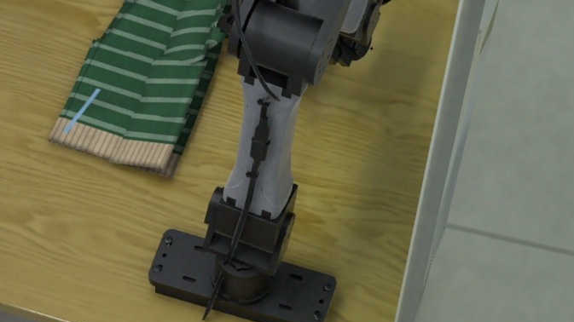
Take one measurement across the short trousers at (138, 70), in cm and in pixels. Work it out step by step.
Actual size: about 14.8 cm
Opposite edges: (88, 51), (204, 95)
Size in the image = sqrt((204 - 88)^2 + (95 - 51)^2) = 124 px
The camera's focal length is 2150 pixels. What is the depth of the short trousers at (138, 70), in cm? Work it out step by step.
Distance = focal length * actual size / size in the image = 2150 * 14.8 / 124 = 256.6 cm
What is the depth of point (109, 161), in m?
2.453
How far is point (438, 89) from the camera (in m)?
2.543
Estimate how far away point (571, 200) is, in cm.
334.9
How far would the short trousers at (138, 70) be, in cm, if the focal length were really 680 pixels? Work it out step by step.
Distance = focal length * actual size / size in the image = 680 * 14.8 / 124 = 81.2 cm
